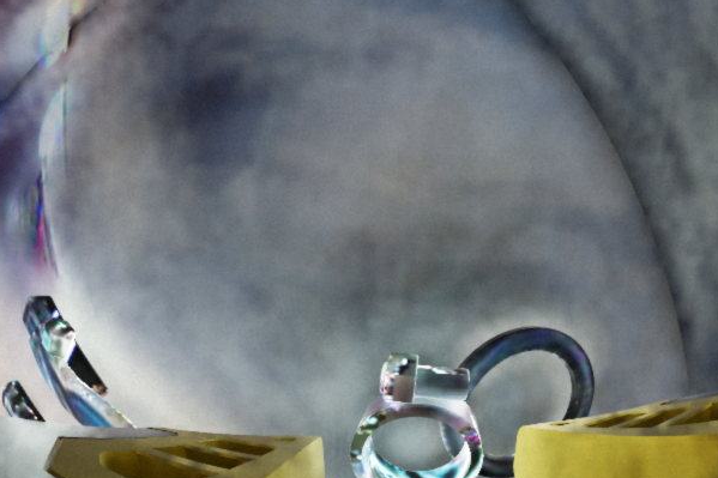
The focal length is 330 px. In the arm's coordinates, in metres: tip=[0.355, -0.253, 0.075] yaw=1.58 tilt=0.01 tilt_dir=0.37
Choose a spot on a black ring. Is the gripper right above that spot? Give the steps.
Black ring: pixel (531, 339)
Where the gripper would land: (416, 428)
Offset right in the picture: about 0.029 m
Offset up in the picture: about 0.025 m
Picture right, in the arm's axes = (cos(yaw), sin(yaw)) = (cos(1.58), sin(1.58)) = (-0.009, 1.000)
Picture up, in the arm's axes = (-sin(yaw), cos(yaw)) = (-1.000, -0.009)
Move = offset right * picture right + offset up * picture up = 0.029 * (-0.009, 1.000) + 0.025 * (-1.000, -0.009) = (-0.025, 0.029) m
Goal = tip + move = (0.355, -0.253) + (-0.025, 0.029) = (0.330, -0.224) m
Length of the move = sqrt((-0.025)^2 + 0.029^2) = 0.038 m
Lined up (within 0.02 m)? 0.038 >= 0.02, so no
